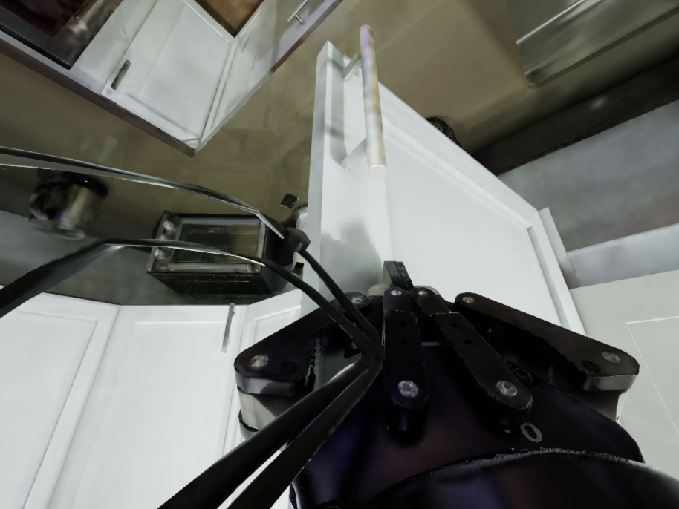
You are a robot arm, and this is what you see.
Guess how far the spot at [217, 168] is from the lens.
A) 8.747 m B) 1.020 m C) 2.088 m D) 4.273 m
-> B)
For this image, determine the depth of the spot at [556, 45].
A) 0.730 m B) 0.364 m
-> A)
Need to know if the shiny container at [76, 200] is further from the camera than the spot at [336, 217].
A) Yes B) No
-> A)
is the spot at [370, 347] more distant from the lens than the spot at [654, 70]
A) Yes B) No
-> B)
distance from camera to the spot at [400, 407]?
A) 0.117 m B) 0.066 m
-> B)
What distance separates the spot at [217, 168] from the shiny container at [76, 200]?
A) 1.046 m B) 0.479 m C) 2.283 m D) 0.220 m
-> B)
